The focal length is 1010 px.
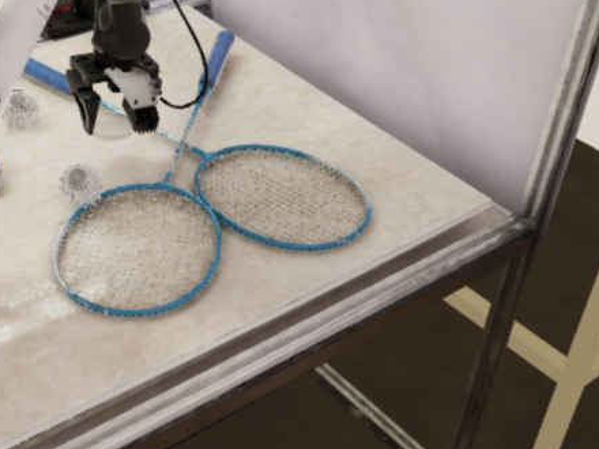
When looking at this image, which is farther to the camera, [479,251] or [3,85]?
[479,251]

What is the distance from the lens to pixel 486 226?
1435 millimetres

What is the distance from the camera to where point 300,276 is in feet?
4.036

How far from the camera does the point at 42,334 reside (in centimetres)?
110.5

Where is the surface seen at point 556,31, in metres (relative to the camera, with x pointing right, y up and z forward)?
(0.320, 0.241, 1.308)

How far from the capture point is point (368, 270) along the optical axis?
50.07 inches

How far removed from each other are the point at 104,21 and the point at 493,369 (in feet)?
2.676

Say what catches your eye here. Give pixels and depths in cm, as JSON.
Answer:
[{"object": "blue badminton racket", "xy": [368, 207], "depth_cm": 134.1}]

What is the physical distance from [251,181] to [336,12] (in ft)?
1.209

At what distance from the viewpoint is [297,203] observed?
1350 mm

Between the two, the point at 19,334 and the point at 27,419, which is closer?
the point at 27,419

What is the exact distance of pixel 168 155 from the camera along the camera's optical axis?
140.9cm

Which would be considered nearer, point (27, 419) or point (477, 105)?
point (27, 419)

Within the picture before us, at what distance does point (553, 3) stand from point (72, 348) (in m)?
0.725

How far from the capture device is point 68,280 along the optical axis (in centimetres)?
118.0

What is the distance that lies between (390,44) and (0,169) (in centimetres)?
60.5

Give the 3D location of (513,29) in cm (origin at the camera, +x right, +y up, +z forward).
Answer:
(27.8, 25.4, 135.5)

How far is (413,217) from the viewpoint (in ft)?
4.433
